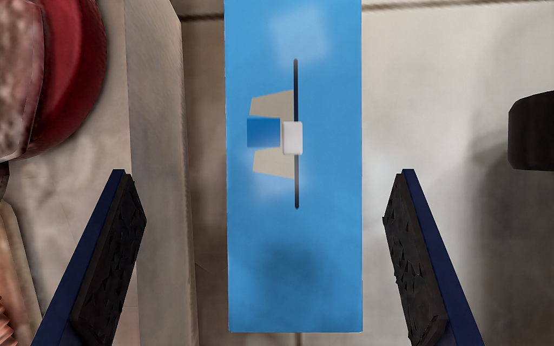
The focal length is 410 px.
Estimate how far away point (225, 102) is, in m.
0.170
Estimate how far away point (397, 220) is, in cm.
13.3
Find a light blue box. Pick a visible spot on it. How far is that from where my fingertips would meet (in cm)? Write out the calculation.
Where the fingertips would meet: pixel (264, 197), depth ~ 14.4 cm
Light blue box: pixel (268, 164), depth ~ 17.0 cm
Forward = object depth - fingertip depth = 17.0 - 14.4 = 2.6 cm
Right of the fingertips ~ 0.1 cm
Down from the fingertips ~ -1.2 cm
Straight-line distance = sqrt(forward**2 + right**2 + down**2) = sqrt(2.6**2 + 0.1**2 + (-1.2)**2) = 2.9 cm
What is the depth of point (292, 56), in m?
0.168
